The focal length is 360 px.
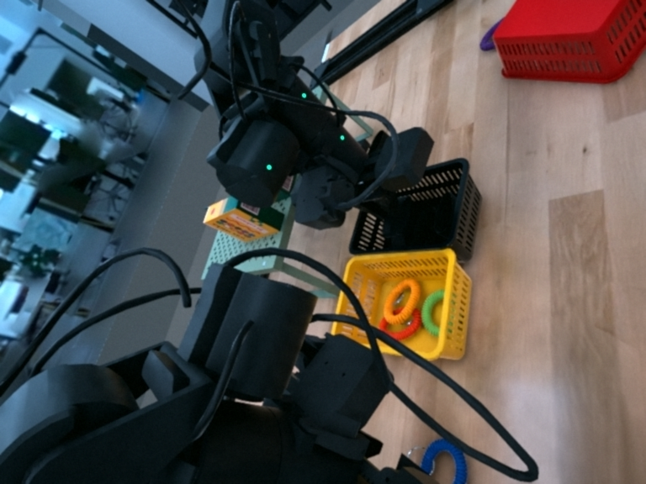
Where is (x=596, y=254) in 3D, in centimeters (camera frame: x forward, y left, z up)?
(32.6, -24.5, -1.1)

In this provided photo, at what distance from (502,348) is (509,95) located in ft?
1.057

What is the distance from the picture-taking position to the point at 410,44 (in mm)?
692

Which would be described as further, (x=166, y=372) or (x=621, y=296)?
(x=621, y=296)

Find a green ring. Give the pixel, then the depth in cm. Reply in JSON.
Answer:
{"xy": [429, 328], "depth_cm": 40.4}

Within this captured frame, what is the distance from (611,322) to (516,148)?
0.726 ft

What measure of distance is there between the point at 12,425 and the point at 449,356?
0.330 m

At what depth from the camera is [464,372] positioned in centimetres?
36.9

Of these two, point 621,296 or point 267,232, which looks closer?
point 621,296

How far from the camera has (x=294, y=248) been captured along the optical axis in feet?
2.305

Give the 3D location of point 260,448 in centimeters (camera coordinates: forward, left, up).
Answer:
(19.5, 3.3, -11.0)

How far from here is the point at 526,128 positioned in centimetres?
43.2

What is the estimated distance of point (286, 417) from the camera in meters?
0.224

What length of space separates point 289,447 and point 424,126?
50.0cm

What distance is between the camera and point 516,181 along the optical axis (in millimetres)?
413

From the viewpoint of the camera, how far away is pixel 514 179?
0.416 metres

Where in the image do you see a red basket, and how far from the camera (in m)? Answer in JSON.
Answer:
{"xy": [580, 21], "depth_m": 0.363}

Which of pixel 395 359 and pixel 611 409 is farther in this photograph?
pixel 395 359

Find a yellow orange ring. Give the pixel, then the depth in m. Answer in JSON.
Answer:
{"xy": [391, 298], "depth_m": 0.454}

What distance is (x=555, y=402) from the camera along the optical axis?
11.97 inches
